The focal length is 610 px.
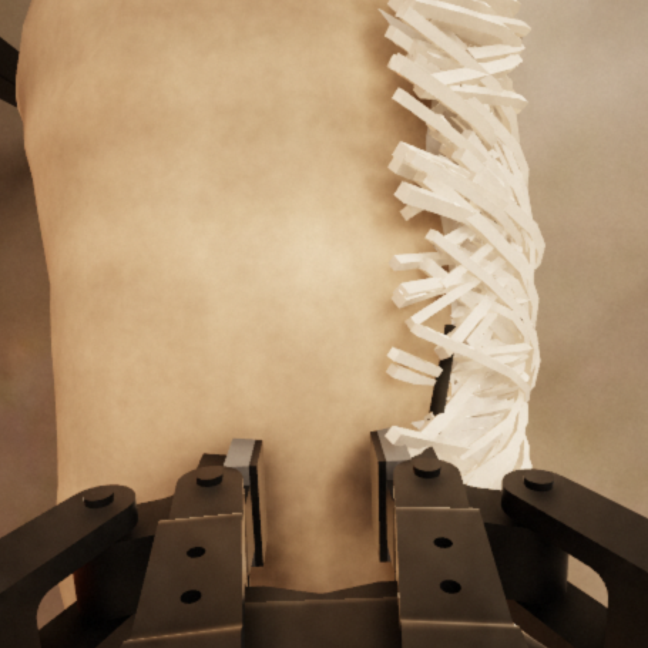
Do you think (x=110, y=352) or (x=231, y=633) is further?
(x=110, y=352)

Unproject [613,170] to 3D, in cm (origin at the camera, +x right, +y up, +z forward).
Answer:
(27.0, 14.4, 57.2)

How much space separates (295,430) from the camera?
0.418 feet

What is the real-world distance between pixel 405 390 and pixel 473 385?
0.02m

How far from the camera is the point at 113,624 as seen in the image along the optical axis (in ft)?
0.34

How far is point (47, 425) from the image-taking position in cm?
62.0

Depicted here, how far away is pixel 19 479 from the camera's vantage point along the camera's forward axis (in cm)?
62.3

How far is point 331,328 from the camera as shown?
123mm

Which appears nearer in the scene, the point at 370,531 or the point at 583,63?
the point at 370,531

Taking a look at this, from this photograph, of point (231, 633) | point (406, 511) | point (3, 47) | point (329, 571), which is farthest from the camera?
point (3, 47)

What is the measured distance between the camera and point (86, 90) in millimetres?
133

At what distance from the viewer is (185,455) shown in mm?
135

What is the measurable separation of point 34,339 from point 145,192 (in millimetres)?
555

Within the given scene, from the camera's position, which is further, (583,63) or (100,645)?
(583,63)

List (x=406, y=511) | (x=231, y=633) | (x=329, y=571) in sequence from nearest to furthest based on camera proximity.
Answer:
(x=231, y=633)
(x=406, y=511)
(x=329, y=571)

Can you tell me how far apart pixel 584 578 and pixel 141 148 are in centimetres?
60.1

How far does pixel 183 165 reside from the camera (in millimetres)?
129

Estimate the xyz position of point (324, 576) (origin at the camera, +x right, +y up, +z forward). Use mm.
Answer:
(0, -54, 130)

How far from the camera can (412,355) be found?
0.432ft

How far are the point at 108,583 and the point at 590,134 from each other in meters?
0.59

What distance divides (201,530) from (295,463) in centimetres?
4.5

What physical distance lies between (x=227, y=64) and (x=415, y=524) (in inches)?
3.79

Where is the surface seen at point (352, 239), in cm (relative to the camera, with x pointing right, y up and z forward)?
(0.6, 1.7, 12.4)
